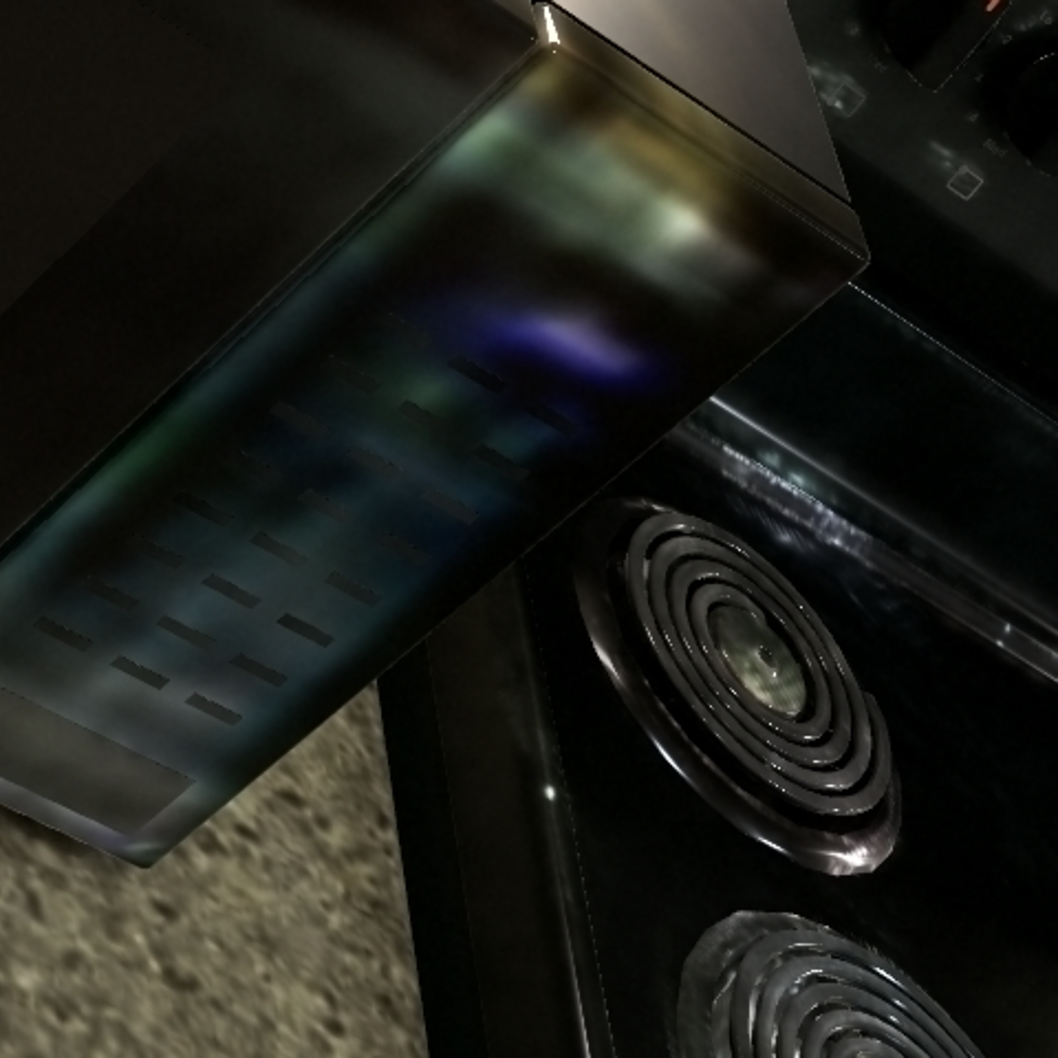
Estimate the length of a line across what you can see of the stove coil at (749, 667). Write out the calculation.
Real size ≈ 14.7 cm
Edges: (628, 546), (879, 797)
Size in pixels = sqrt((879 - 628)^2 + (797 - 546)^2) = 355 px
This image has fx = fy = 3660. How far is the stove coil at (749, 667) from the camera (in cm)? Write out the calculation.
Distance from the camera = focal length * real size / size in pixels = 3660 * 14.7 / 355 = 151.6 cm
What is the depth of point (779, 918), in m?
1.400
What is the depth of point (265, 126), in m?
0.983
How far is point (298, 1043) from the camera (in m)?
1.228
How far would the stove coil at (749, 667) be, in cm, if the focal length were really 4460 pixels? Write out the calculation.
Distance from the camera = focal length * real size / size in pixels = 4460 * 14.7 / 355 = 184.7 cm
